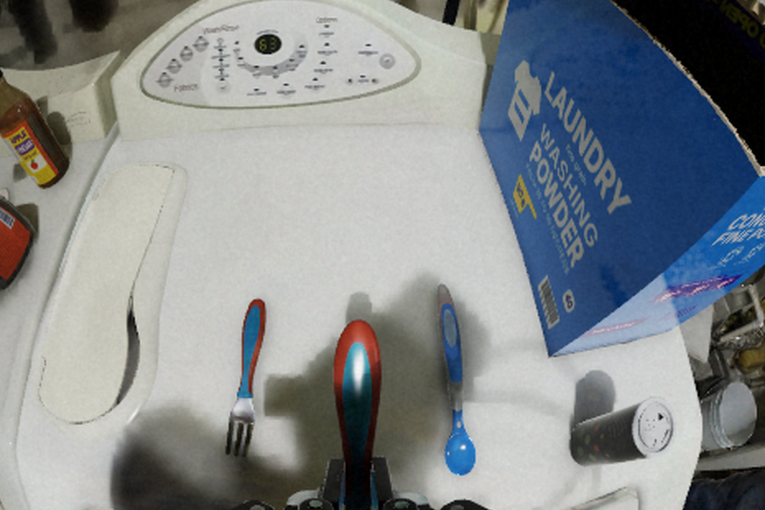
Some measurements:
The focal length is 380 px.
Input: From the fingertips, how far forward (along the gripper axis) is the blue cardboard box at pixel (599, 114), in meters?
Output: about 0.036 m
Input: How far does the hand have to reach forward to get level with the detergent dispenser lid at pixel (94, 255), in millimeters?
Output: about 185 mm
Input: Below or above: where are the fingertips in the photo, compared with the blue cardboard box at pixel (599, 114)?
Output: below
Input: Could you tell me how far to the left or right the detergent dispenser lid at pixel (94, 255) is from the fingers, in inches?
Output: left 11.1 in
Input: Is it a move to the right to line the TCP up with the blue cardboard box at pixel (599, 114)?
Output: yes
